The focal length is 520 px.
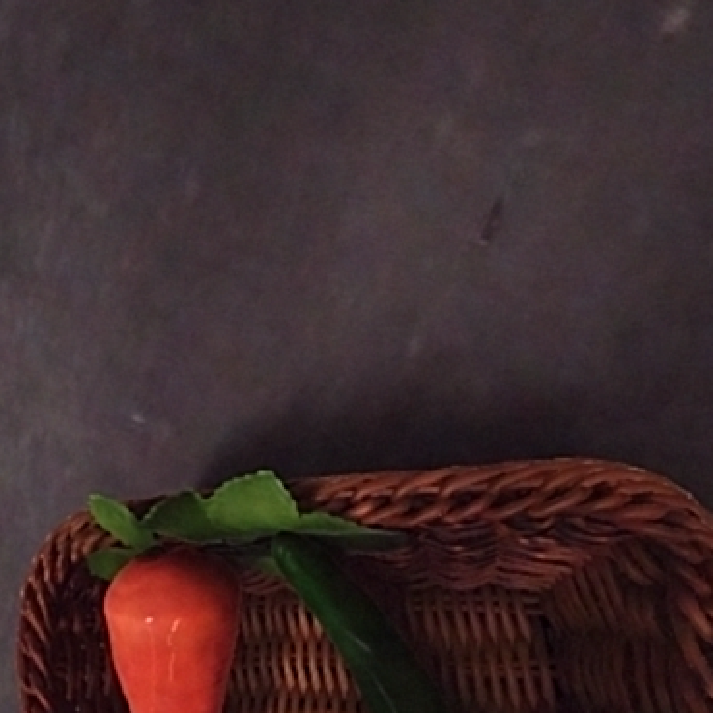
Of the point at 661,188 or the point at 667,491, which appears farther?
the point at 661,188

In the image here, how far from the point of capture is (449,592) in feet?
0.520

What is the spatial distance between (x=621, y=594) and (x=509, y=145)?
164mm

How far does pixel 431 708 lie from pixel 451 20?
0.251 m

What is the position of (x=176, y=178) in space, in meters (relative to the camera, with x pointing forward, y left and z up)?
(0.268, 0.082, 0.072)

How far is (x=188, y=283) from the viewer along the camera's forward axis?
24.8 centimetres

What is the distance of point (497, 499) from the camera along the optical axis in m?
0.124

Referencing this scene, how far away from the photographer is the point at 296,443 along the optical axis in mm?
207

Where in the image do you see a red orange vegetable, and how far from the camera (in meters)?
(147, 619), 0.124 meters

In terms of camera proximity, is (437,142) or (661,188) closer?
(661,188)

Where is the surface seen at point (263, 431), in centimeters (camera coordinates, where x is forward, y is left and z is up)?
(21.3, 3.8, -3.5)

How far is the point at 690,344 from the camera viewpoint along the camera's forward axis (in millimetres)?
178

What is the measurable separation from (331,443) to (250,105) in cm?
15.6

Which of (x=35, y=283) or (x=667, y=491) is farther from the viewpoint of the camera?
(x=35, y=283)

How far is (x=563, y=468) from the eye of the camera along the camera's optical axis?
0.385ft

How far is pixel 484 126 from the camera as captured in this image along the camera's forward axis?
0.746 ft

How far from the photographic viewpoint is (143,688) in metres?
0.125

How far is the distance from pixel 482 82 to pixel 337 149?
5.9 centimetres
